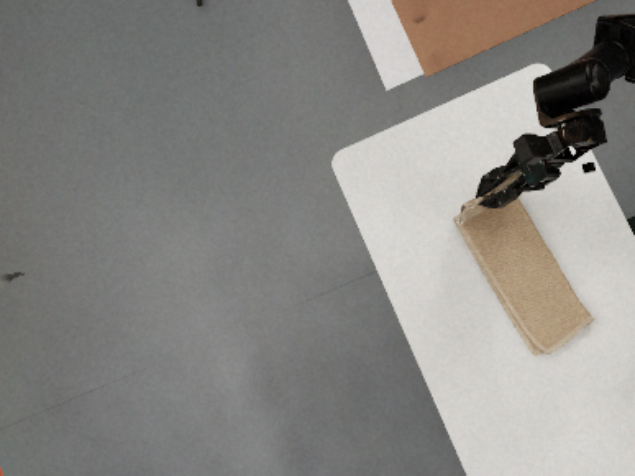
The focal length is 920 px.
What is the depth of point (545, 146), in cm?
164.2
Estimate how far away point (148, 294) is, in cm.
314.1
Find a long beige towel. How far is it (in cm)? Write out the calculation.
Location: (486, 237)
Opposite edges: (491, 287), (552, 253)
Apparent size = sqrt((552 - 491)^2 + (287 - 253)^2) = 70 px
Real size: about 16.7 cm
Distance = focal length * real size / apparent size = 920 * 16.7 / 70 = 219.5 cm
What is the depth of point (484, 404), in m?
2.166
